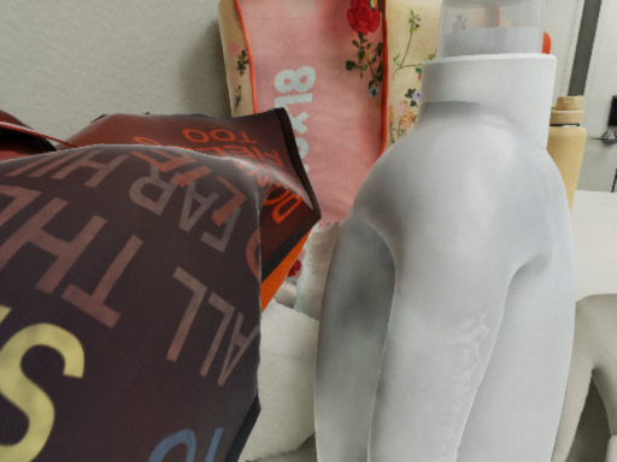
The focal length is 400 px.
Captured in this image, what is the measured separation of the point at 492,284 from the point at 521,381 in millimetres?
71

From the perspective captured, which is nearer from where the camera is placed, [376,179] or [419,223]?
[419,223]

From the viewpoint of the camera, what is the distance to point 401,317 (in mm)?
130

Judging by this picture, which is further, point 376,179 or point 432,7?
point 432,7

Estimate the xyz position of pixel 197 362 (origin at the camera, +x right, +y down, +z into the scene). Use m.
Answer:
(-0.037, 0.044, 0.132)

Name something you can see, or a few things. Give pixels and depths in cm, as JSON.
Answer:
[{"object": "white detergent jug", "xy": [486, 264], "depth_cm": 12.0}]

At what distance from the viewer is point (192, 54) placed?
0.553m

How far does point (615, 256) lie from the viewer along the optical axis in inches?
26.81

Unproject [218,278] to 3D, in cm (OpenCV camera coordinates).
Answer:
(-3.4, 1.8, 14.9)

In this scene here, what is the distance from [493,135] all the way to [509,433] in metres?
0.123

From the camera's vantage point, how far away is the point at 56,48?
0.389 metres

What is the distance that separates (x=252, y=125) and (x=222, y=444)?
10.15 inches

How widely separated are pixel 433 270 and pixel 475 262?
1.2cm

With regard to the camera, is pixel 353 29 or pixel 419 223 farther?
pixel 353 29

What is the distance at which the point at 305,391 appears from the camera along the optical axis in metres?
0.287

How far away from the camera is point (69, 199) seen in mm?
114

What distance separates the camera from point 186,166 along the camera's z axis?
16.3cm

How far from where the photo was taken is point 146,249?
0.413 feet
